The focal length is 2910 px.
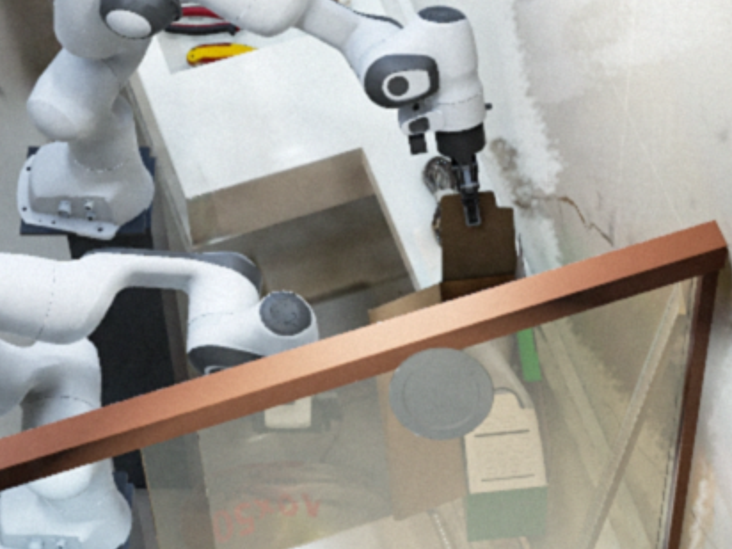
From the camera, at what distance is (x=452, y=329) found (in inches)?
133.69

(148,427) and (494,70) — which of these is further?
(494,70)

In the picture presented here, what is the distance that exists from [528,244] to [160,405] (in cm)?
127.5

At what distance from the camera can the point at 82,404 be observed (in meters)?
4.123

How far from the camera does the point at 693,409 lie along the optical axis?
12.464 ft

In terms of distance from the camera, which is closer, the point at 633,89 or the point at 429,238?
the point at 633,89

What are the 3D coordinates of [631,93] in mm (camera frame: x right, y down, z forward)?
(335, -228, 3666)

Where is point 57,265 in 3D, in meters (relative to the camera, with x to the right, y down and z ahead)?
(-0.411, -0.012, 3.870)

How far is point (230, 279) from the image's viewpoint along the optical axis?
397.0 cm

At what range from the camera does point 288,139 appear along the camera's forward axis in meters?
4.816

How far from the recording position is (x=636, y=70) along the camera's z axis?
11.844 ft

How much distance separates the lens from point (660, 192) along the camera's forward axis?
3.675 m

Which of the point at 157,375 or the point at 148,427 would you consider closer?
the point at 148,427

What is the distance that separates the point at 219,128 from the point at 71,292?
102.5 cm

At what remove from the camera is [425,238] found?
4.705m

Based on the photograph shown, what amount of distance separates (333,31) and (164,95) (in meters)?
0.619

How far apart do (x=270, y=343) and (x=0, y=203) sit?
2.055 meters
